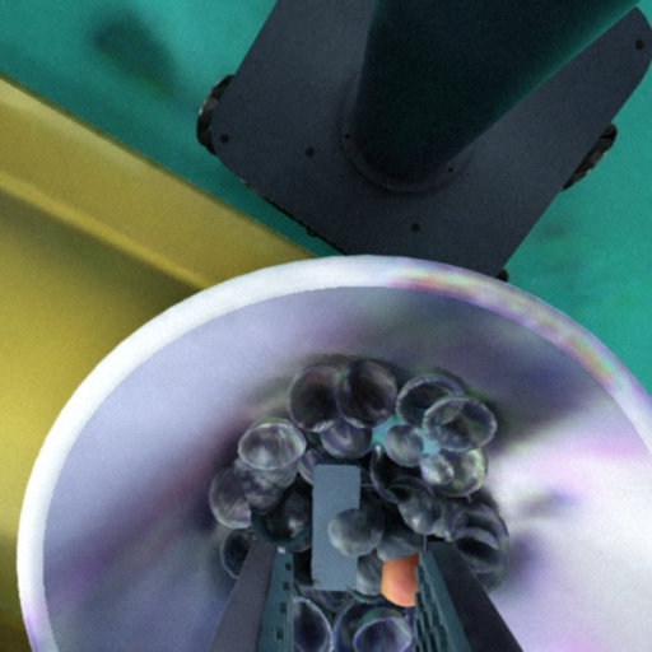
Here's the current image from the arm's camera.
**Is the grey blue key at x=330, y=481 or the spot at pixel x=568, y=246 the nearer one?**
The grey blue key at x=330, y=481.

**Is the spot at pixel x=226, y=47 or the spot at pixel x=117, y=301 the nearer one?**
The spot at pixel x=117, y=301.

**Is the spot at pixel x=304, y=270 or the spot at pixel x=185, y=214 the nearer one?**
The spot at pixel x=304, y=270.

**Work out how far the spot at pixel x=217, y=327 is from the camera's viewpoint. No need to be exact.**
~6 cm.

